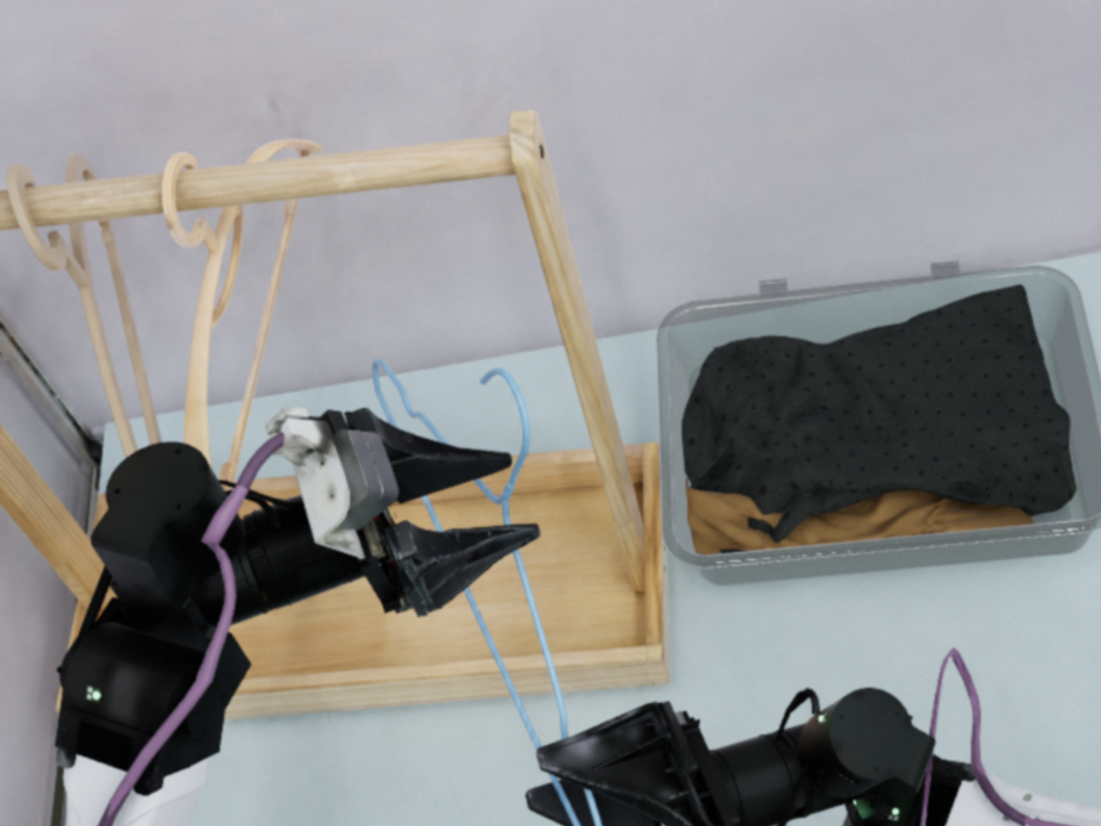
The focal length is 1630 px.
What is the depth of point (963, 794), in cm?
103.6
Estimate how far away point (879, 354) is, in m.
1.591
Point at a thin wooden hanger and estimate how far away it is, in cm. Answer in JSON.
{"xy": [56, 251], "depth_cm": 117.1}
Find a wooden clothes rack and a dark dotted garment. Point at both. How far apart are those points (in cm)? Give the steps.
Wooden clothes rack: pixel (591, 494), depth ≈ 163.5 cm
Dark dotted garment: pixel (844, 418), depth ≈ 156.2 cm
Offset across the image ≈ 25.9 cm
Depth offset = 163.5 - 156.2 = 7.3 cm
Straight-line distance = sqrt(offset across the image^2 + depth offset^2) = sqrt(25.9^2 + 7.3^2) = 26.9 cm
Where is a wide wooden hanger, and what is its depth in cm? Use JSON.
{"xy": [197, 415], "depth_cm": 115.6}
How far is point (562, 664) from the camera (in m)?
1.477
